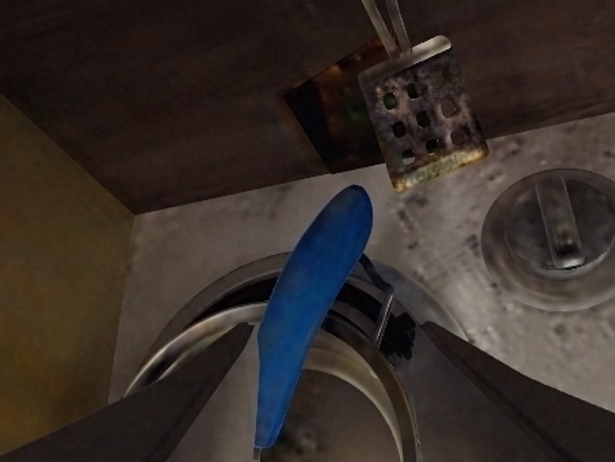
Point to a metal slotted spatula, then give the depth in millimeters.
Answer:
(417, 56), 188 millimeters

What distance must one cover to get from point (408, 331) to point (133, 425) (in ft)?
0.616

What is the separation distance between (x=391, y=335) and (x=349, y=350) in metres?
0.027

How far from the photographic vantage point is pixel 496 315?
25.1 centimetres

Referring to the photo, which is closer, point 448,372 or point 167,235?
point 448,372

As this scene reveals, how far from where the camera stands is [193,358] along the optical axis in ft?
0.292

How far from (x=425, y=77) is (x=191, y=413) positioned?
0.468 ft

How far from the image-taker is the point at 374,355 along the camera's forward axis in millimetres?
207

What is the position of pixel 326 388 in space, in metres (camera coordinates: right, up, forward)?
(0.006, -0.051, 0.239)

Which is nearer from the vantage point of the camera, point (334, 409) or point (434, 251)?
point (334, 409)

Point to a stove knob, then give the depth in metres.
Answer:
(563, 241), 0.234 metres

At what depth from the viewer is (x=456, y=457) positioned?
8.8 cm

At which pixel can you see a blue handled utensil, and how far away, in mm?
(284, 350), 211 mm

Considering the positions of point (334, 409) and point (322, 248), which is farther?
point (334, 409)

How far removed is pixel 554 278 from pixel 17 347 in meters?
0.182

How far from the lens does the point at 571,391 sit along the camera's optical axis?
9.09 inches

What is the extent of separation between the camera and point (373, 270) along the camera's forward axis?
0.737 ft

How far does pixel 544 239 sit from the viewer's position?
0.806 ft

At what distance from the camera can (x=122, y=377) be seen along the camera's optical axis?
294 mm

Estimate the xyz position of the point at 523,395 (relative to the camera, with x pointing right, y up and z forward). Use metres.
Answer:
(0.021, -0.016, 0.071)
